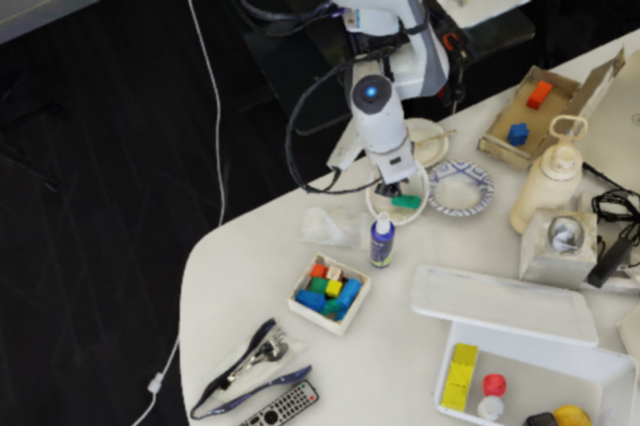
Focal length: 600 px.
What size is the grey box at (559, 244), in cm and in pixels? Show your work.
True span ≈ 16.6 cm
Endpoints: (555, 287), (563, 210)
Span in the image = √((563 − 555)² + (287 − 210)²) = 77 px
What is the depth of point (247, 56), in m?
2.722
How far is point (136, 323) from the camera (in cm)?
222.8
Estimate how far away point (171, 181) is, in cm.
248.7
